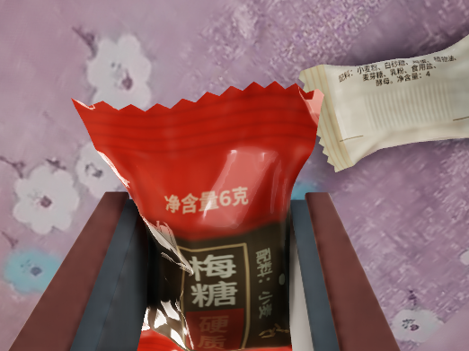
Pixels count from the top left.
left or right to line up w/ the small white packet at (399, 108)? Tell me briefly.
right
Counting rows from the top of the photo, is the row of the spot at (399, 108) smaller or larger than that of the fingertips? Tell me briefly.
The row number is smaller for the spot at (399, 108).
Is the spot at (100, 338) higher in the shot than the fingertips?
No.
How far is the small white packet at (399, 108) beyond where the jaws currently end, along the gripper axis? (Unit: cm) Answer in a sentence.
It's 6.2 centimeters.
